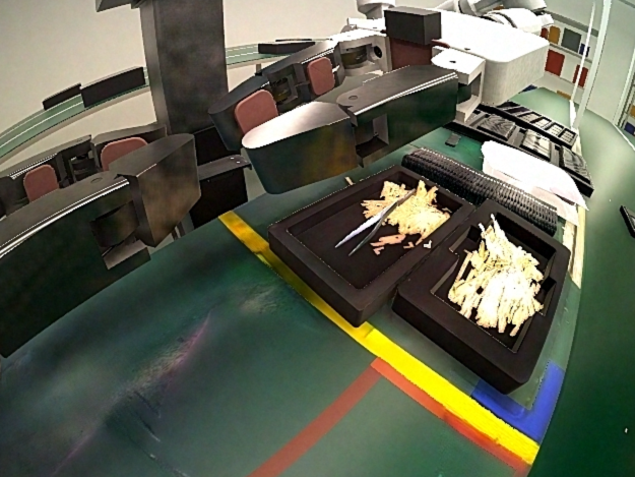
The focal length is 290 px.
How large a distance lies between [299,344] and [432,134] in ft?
1.676

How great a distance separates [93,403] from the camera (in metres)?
0.157

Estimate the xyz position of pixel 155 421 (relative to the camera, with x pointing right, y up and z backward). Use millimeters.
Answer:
(-118, -130, -157)

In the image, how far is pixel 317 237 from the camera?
28.8 centimetres

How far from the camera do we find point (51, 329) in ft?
0.652

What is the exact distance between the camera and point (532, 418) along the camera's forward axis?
150 mm

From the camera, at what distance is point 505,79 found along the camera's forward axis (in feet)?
0.503

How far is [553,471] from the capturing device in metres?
0.116

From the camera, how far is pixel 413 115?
145 mm

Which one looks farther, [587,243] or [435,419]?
[587,243]

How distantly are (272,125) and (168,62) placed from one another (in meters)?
0.383

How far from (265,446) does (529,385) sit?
211mm

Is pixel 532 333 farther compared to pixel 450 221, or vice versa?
pixel 450 221

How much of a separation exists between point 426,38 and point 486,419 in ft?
0.931

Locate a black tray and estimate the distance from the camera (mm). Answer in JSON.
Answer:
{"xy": [332, 222], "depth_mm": 306}

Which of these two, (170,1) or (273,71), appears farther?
(170,1)

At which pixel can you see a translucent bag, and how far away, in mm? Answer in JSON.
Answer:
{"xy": [493, 153], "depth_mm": 423}

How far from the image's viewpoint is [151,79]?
42.1cm

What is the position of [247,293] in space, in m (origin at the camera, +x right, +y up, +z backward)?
(-0.062, -0.048, -0.248)
